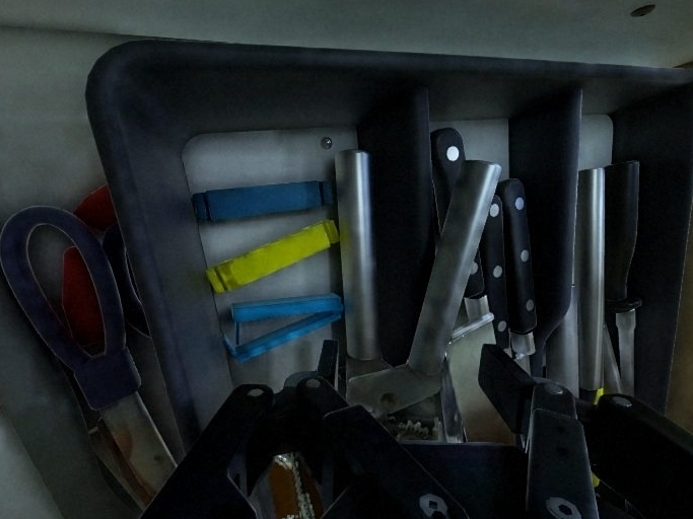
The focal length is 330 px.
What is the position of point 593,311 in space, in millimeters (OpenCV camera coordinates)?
(177, 39, 232)

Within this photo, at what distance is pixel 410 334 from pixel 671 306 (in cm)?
22.8

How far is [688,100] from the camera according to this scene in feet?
0.73

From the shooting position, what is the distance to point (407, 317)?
0.17m

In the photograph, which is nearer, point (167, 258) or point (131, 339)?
point (167, 258)

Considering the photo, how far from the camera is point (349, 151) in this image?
15.5 centimetres

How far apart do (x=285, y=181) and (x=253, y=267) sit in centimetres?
4.5

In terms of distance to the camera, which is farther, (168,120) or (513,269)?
(513,269)

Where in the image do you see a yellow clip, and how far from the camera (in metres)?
(253, 267), 0.151 metres

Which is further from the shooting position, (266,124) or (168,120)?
(266,124)

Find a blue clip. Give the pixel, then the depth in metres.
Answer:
(286, 306), 0.158 metres

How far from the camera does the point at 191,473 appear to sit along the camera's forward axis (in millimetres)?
72

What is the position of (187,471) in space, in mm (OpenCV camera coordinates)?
(-36, 49, 72)

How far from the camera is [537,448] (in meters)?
0.08

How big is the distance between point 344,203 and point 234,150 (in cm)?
5.5

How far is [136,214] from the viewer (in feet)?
0.32

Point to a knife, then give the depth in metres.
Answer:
(515, 264), 0.207 metres

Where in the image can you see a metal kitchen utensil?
(398, 398)

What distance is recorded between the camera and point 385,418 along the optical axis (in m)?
0.16

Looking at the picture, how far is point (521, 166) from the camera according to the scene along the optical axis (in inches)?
8.33

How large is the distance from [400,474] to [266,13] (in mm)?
158
